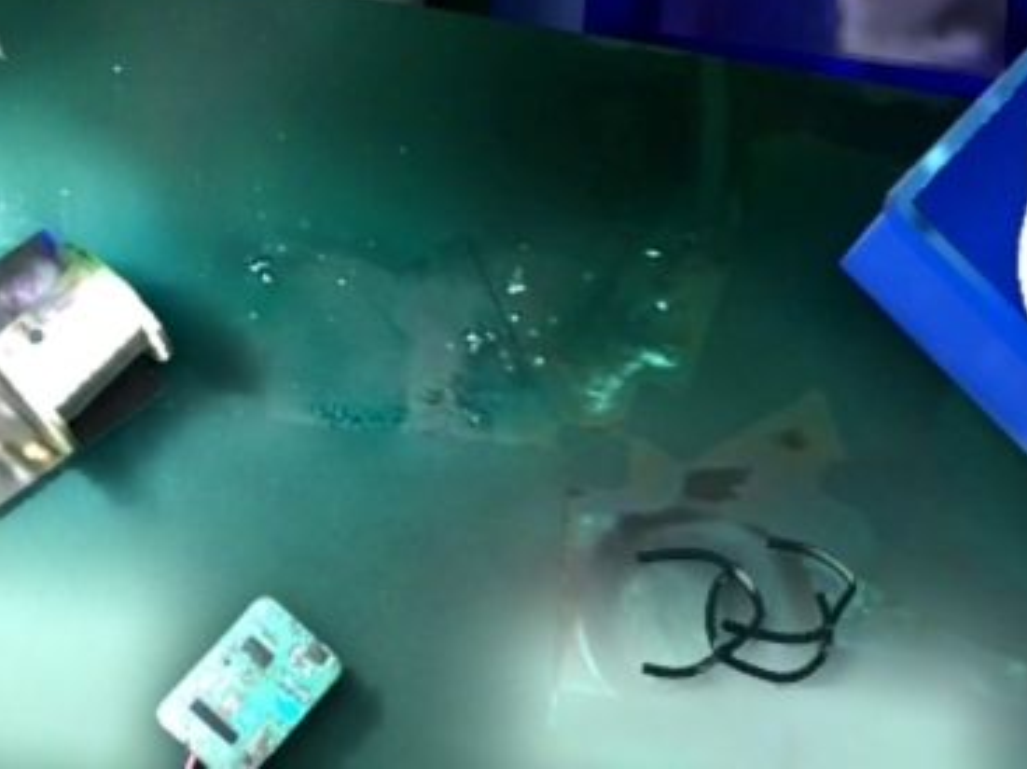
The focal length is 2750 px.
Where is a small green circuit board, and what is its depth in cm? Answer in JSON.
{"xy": [275, 658], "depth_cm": 104.7}
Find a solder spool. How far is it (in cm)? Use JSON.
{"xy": [40, 387], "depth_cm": 101.6}
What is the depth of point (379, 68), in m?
1.13
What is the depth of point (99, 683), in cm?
105.4
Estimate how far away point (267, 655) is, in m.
1.04
